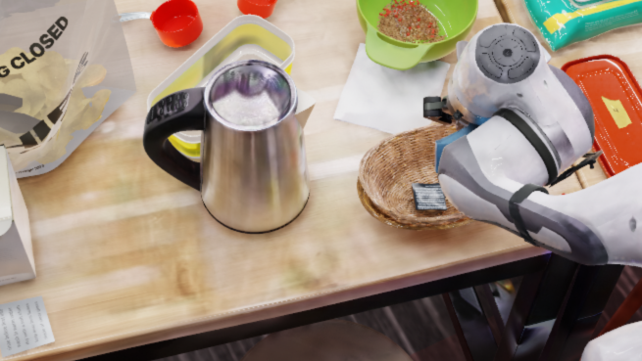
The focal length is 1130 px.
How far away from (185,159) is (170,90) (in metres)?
0.139

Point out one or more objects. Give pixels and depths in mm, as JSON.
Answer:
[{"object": "steel kettle", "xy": [245, 168], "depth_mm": 1465}]

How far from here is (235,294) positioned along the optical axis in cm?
152.9

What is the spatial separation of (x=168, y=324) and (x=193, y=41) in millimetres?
486

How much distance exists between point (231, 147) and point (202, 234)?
0.190 m

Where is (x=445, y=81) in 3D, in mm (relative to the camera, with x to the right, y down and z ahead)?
(192, -152, 1737)

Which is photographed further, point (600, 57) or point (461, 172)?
point (600, 57)

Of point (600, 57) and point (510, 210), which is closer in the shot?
point (510, 210)

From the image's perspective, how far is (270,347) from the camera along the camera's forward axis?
1826 millimetres

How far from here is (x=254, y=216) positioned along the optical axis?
1546mm

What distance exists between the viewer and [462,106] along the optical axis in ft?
4.350

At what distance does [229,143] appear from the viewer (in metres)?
1.434

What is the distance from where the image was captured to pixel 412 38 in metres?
1.763

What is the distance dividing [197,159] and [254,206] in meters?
0.163

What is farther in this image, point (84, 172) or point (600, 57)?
point (600, 57)

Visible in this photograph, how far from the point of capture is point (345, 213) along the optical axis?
5.257 feet

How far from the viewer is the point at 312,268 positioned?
1553 mm

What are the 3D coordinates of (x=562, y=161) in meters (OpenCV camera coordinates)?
(0.264, -0.020, 1.232)
